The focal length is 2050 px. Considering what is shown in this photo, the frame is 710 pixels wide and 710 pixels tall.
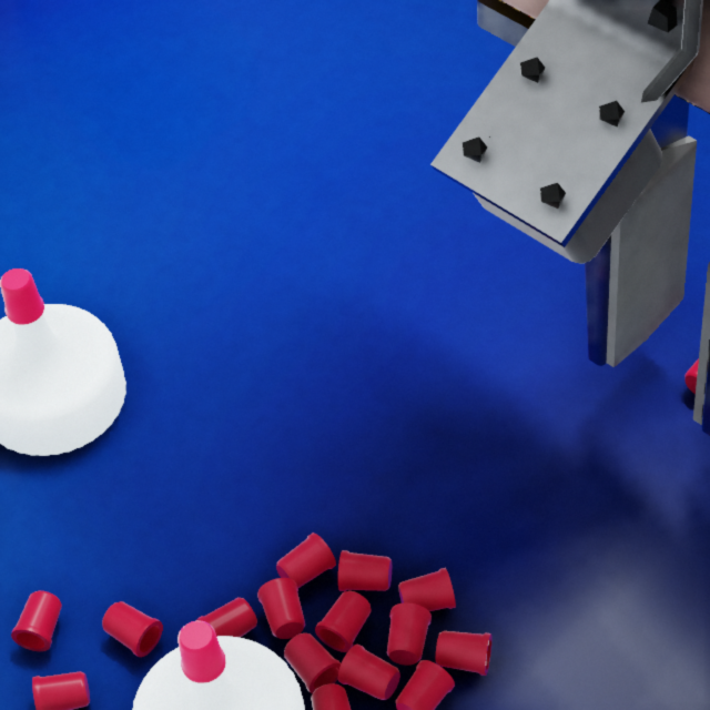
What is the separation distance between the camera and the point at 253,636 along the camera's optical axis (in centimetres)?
41.4

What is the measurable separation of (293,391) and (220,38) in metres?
0.12

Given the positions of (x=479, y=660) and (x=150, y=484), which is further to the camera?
(x=150, y=484)

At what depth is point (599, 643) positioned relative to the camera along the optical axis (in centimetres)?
40.6

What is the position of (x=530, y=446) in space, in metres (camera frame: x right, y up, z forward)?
(0.038, -0.020, 0.438)

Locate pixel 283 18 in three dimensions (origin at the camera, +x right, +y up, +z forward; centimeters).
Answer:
(-1.8, 8.7, 52.9)

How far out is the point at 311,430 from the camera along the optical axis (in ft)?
1.46

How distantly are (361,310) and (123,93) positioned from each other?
0.10 m

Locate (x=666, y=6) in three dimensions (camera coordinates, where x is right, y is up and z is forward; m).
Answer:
(0.048, 0.054, 0.315)

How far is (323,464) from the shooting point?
1.440 feet

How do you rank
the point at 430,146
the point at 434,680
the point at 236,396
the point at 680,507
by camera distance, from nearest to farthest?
the point at 434,680 < the point at 680,507 < the point at 236,396 < the point at 430,146

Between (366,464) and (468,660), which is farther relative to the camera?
(366,464)

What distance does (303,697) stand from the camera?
1.325 ft

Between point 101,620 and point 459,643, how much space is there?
75 mm

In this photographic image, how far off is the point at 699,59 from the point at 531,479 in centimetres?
13.1

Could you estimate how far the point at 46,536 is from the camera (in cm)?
43.3

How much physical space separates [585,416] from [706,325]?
55 mm

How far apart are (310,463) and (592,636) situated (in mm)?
73

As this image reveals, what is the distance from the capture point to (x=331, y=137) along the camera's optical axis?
1.642ft

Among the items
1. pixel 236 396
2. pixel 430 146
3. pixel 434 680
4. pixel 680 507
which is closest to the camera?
pixel 434 680

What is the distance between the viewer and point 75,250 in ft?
1.59

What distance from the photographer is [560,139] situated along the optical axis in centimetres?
32.5

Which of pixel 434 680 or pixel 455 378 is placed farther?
pixel 455 378
